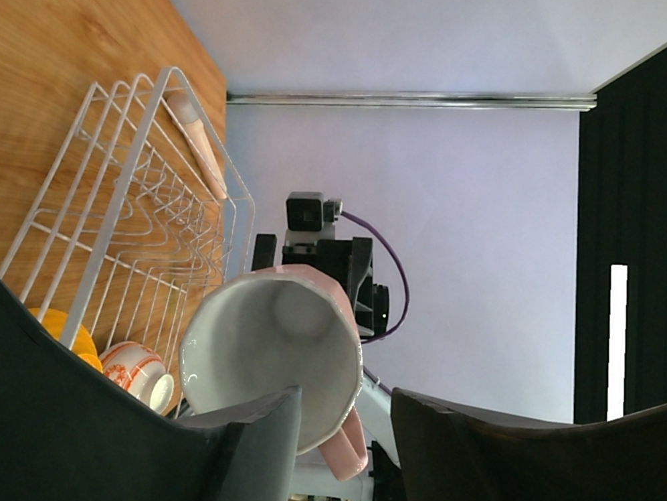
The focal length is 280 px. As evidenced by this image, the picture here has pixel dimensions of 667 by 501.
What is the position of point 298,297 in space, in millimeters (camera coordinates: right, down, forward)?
(-28, 38, 232)

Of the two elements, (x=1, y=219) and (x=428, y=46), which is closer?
(x=1, y=219)

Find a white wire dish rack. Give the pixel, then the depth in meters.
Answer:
(135, 149), 0.258 meters

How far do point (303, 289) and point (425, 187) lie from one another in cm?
63.3

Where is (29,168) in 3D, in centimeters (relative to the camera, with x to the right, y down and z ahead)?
(-29.0, -7.8, 27.5)

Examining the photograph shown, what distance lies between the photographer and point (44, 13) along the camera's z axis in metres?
0.284

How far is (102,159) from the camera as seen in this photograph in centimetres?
35.5

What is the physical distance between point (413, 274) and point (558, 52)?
56.7 cm

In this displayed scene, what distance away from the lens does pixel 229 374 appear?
0.162 m

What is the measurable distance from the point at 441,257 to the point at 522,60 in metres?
0.473

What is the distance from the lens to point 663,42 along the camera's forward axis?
1.783ft

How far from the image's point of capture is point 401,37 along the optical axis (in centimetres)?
55.6

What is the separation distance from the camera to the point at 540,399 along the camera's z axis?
0.753 m

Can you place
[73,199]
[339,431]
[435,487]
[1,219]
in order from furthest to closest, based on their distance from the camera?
1. [73,199]
2. [1,219]
3. [339,431]
4. [435,487]

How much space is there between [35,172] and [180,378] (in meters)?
0.300

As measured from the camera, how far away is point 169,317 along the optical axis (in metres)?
0.502

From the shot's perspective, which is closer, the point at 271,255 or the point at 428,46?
the point at 271,255

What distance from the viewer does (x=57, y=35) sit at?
297mm
